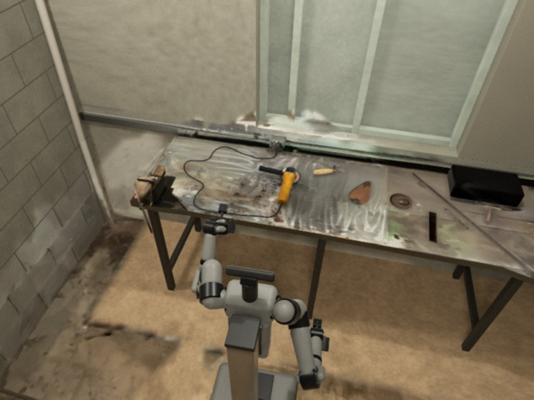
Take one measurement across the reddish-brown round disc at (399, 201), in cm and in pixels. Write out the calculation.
Actual span ~ 13.0 cm
Edges: (390, 201), (412, 201)
Span in pixels = 412 - 390 = 22 px
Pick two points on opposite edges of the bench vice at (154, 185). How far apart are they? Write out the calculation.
Actual span ~ 15.8 cm
Edges: (148, 175), (163, 199)
Span in pixels = sqrt((163 - 148)**2 + (199 - 175)**2) = 28 px
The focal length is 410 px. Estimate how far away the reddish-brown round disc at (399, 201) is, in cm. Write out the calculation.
Depth = focal length * actual span / span in pixels = 410 * 13.0 / 22 = 242.3 cm
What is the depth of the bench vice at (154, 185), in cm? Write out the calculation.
Depth = focal length * actual span / span in pixels = 410 * 15.8 / 28 = 231.4 cm
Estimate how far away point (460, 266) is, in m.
3.052
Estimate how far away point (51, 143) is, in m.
2.672
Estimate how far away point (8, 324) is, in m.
2.564
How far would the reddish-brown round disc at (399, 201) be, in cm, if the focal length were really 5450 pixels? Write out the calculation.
Depth = focal length * actual span / span in pixels = 5450 * 13.0 / 22 = 3220.5 cm
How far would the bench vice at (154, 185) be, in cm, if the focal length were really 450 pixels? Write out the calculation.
Depth = focal length * actual span / span in pixels = 450 * 15.8 / 28 = 253.9 cm
